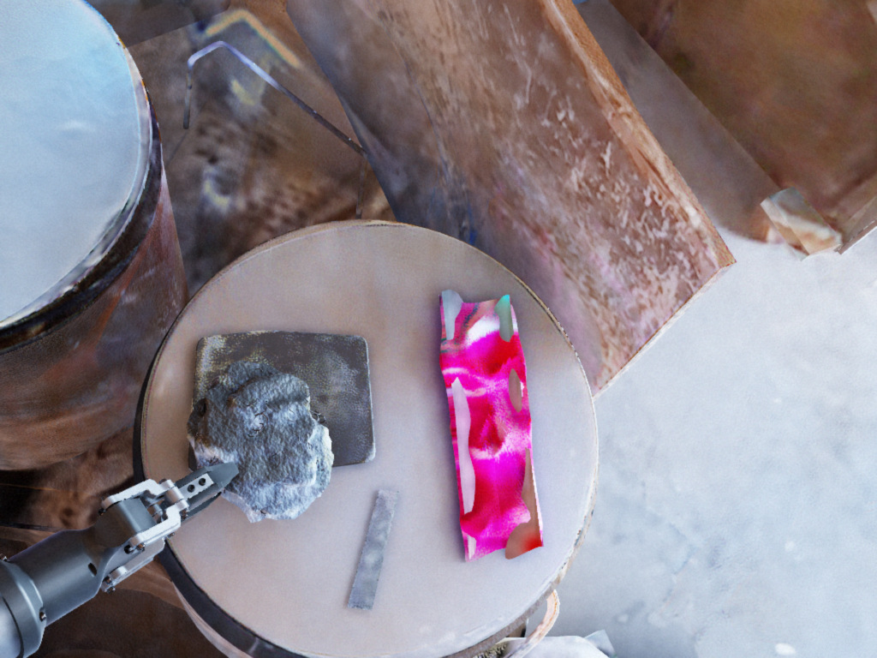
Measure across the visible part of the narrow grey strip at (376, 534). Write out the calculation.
Physical size ≈ 9.6 cm
Edge pixels: (359, 609), (386, 490)
Size in the image = √((386 − 359)² + (609 − 490)²) = 122 px
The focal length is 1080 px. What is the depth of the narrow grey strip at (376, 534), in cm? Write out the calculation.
Depth = focal length × physical size ÷ size in the image = 1080 × 9.6 ÷ 122 = 85.0 cm
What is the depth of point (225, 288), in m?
0.922
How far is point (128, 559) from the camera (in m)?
0.745
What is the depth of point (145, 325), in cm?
113.4
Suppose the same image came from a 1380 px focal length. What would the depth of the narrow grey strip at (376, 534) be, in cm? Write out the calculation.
Depth = focal length × physical size ÷ size in the image = 1380 × 9.6 ÷ 122 = 108.6 cm
